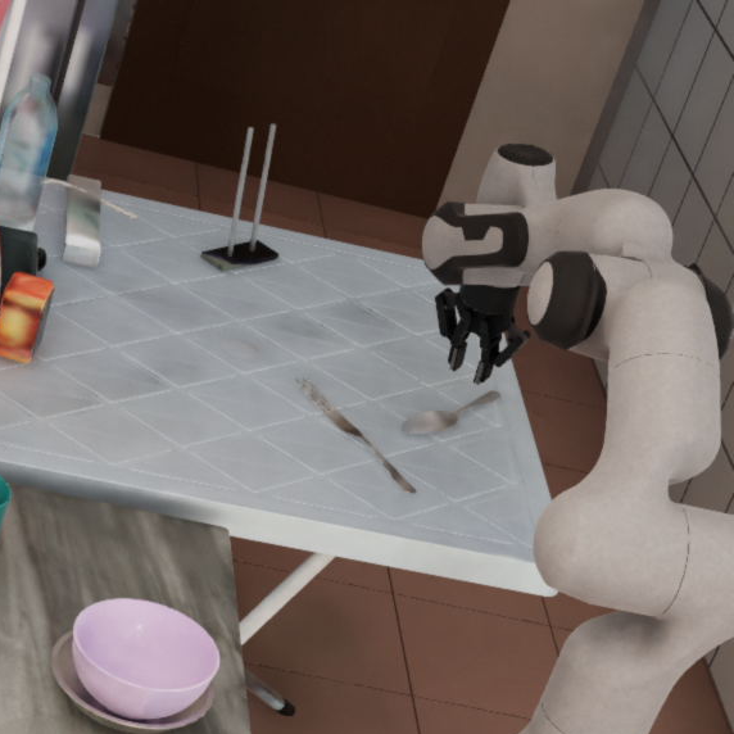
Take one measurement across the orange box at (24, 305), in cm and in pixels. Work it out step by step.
Physical size ≈ 10.8 cm
Opposite edges: (12, 359), (32, 274)
Size in pixels = √((32 - 12)² + (359 - 274)²) = 87 px
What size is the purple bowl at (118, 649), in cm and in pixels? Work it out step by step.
Physical size ≈ 15.0 cm
Opposite edges: (73, 658), (219, 658)
Size in pixels = 219 - 73 = 146 px
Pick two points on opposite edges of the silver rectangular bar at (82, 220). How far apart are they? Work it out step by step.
Physical size ≈ 5.2 cm
Opposite edges: (63, 220), (100, 221)
Size in pixels = √((100 - 63)² + (221 - 220)²) = 37 px
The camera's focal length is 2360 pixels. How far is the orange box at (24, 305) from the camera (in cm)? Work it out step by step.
Distance from the camera = focal length · physical size / size in pixels = 2360 · 10.8 / 87 = 293.0 cm
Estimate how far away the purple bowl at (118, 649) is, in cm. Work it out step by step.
Distance from the camera = focal length · physical size / size in pixels = 2360 · 15.0 / 146 = 242.5 cm
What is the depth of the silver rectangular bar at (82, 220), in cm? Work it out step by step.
Distance from the camera = focal length · physical size / size in pixels = 2360 · 5.2 / 37 = 331.7 cm
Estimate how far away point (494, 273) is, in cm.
280.4
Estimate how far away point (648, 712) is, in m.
2.287
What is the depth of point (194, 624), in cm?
241.5
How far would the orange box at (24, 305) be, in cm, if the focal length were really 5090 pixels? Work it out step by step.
Distance from the camera = focal length · physical size / size in pixels = 5090 · 10.8 / 87 = 631.9 cm
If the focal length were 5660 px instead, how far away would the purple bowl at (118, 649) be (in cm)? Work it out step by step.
Distance from the camera = focal length · physical size / size in pixels = 5660 · 15.0 / 146 = 581.5 cm
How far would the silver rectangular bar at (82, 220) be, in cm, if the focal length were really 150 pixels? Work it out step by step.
Distance from the camera = focal length · physical size / size in pixels = 150 · 5.2 / 37 = 21.1 cm
